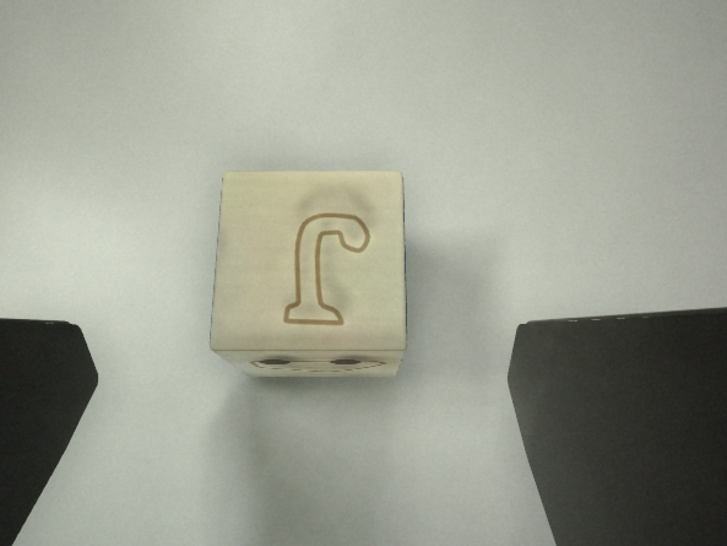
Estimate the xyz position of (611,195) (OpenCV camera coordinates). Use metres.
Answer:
(0.053, -0.016, 0.126)

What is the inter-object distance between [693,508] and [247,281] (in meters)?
0.064

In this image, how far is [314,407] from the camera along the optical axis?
0.113 meters

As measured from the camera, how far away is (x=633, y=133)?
0.131 metres

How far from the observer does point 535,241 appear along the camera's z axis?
0.123 meters

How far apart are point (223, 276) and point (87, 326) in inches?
1.76

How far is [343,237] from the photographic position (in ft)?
0.299

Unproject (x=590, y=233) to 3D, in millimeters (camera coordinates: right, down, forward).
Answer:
(47, -8, 123)

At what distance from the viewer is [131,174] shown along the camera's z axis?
0.127 m

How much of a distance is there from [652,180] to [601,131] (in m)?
0.015

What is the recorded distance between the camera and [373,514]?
107 millimetres

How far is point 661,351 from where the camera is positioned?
0.150 ft

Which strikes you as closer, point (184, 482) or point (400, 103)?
point (184, 482)

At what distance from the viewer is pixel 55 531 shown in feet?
0.348

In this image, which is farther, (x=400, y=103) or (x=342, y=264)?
(x=400, y=103)

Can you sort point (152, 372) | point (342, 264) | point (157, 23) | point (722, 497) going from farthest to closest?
point (157, 23) → point (152, 372) → point (342, 264) → point (722, 497)

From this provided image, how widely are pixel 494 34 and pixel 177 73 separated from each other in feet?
0.242
